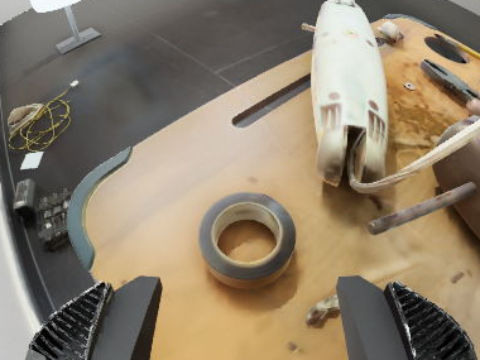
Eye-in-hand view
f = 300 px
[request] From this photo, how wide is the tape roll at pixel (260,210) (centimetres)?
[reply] 5.5
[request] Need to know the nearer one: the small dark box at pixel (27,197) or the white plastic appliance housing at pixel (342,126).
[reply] white plastic appliance housing
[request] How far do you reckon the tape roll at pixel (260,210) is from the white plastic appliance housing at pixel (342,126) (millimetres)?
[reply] 75
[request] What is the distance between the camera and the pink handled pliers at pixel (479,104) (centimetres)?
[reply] 24.9
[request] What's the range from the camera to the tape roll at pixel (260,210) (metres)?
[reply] 0.180
